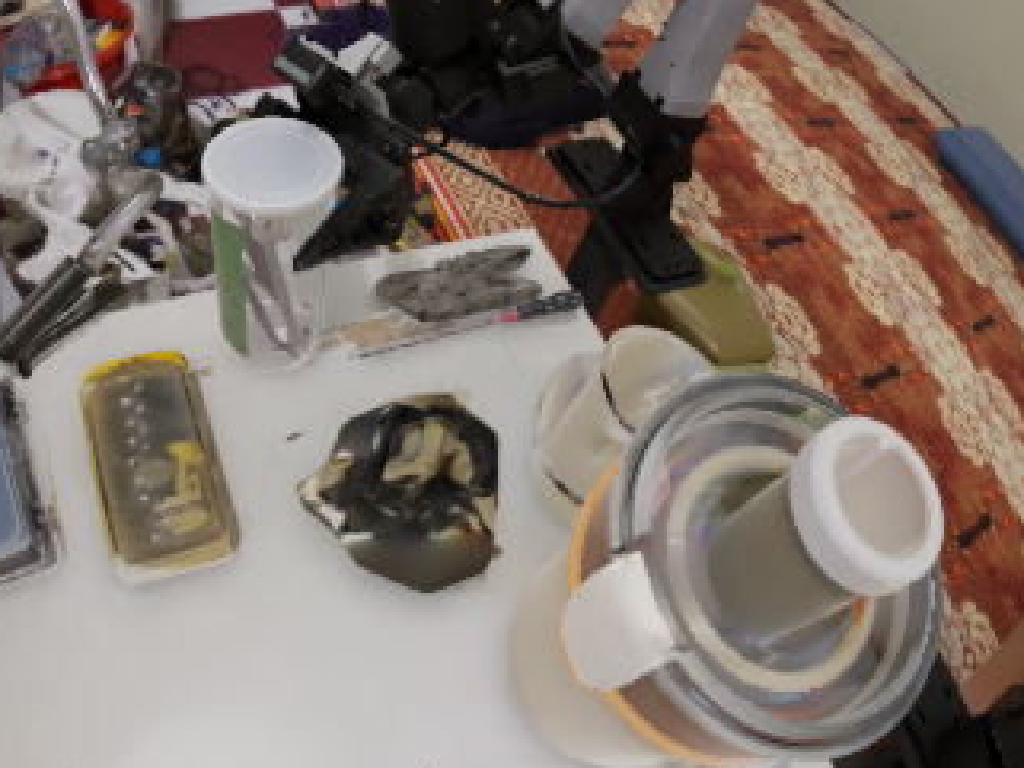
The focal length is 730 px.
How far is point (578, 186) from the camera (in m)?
0.738
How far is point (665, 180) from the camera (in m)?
0.648
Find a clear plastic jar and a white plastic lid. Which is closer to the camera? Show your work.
Clear plastic jar: at (288, 304), depth: about 49.9 cm
White plastic lid: at (288, 183), depth: about 43.2 cm
Compare the depths: 43.2 < 49.9
Closer: white plastic lid
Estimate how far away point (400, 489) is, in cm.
47.8
